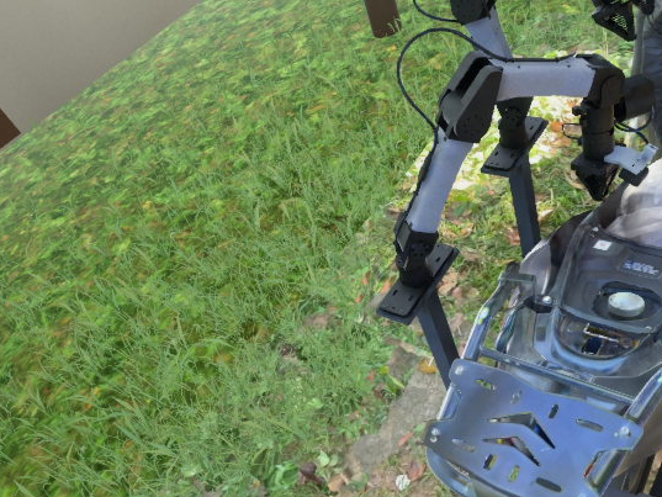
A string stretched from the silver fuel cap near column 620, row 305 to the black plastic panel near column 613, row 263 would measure 137 millimetres.
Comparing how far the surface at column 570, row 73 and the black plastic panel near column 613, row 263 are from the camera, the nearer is the surface at column 570, row 73.
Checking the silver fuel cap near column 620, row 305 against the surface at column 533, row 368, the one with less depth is the surface at column 533, row 368.
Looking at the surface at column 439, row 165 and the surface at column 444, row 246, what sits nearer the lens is the surface at column 439, row 165.
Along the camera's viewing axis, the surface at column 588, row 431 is 763 millimetres out.
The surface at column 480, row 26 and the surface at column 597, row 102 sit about 323 millimetres from each other.
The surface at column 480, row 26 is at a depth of 1239 millimetres.
